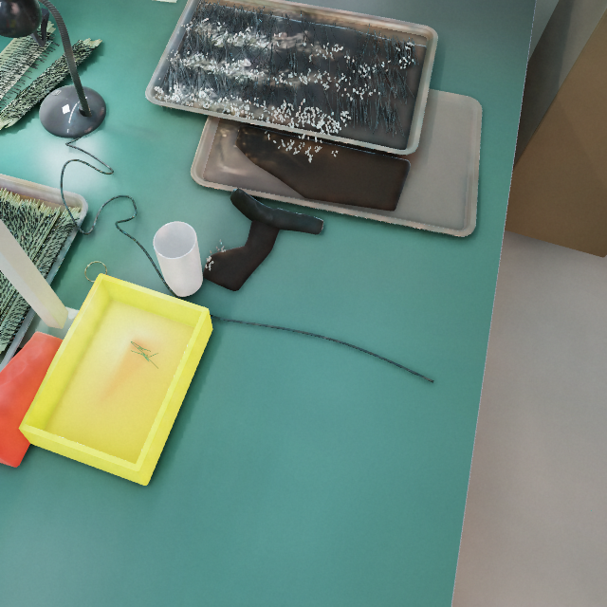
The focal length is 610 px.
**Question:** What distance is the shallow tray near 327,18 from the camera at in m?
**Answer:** 1.48

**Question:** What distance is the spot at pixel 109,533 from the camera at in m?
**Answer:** 0.97

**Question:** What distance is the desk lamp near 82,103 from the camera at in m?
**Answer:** 1.26

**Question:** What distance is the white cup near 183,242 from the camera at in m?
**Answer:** 1.10

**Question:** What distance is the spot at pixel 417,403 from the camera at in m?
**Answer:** 1.08

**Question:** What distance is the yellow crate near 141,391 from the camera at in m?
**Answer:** 1.07

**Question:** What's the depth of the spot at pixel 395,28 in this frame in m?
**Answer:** 1.46

